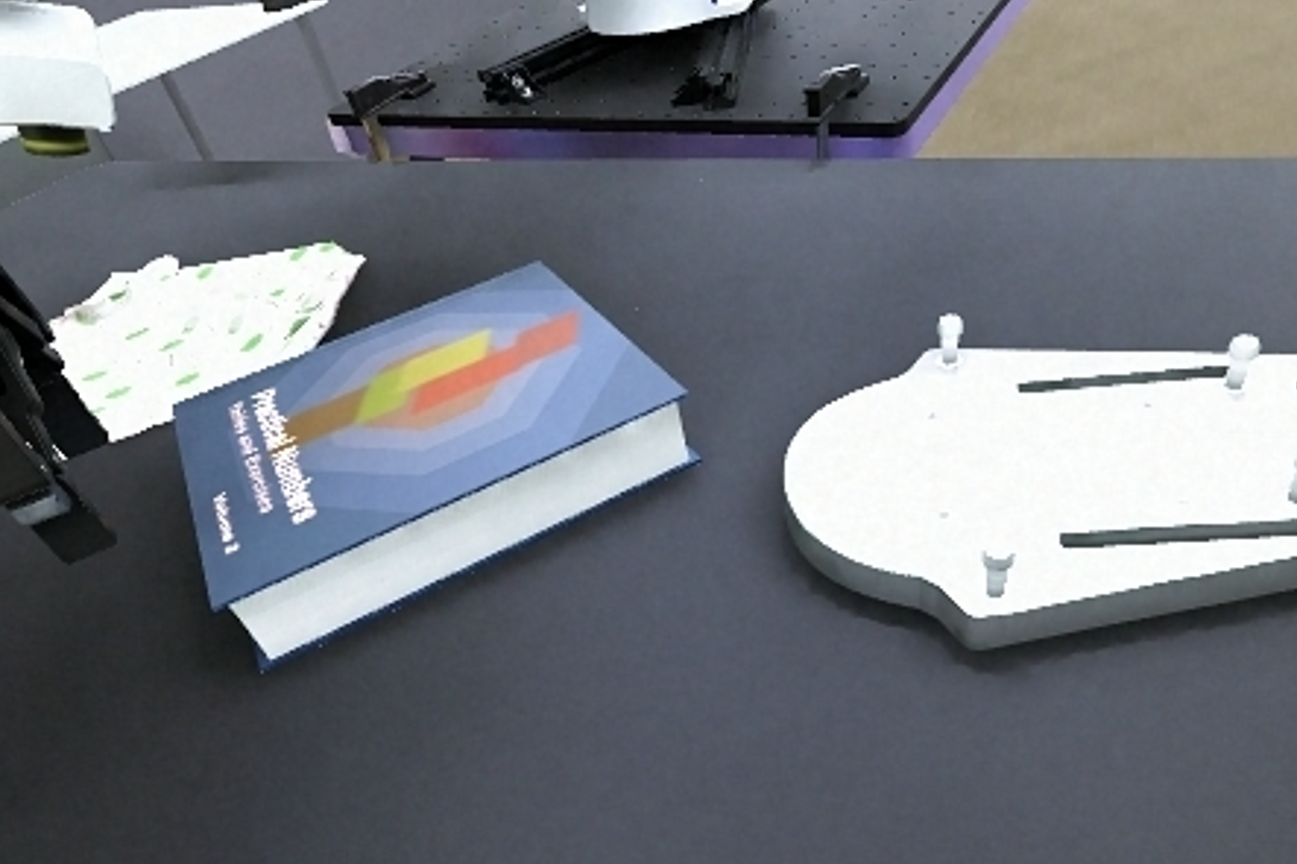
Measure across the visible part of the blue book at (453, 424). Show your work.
Real span ≈ 23.4 cm
Edge pixels: (199, 547), (629, 341)
Span in pixels = √((629 − 199)² + (547 − 341)²) = 477 px
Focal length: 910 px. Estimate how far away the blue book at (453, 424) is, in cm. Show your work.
Depth = focal length × real span ÷ span in pixels = 910 × 23.4 ÷ 477 = 44.6 cm
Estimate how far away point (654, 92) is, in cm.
87.5
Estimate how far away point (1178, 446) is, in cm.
40.3
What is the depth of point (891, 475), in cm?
41.8
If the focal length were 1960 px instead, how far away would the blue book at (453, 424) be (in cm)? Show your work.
Depth = focal length × real span ÷ span in pixels = 1960 × 23.4 ÷ 477 = 96.2 cm
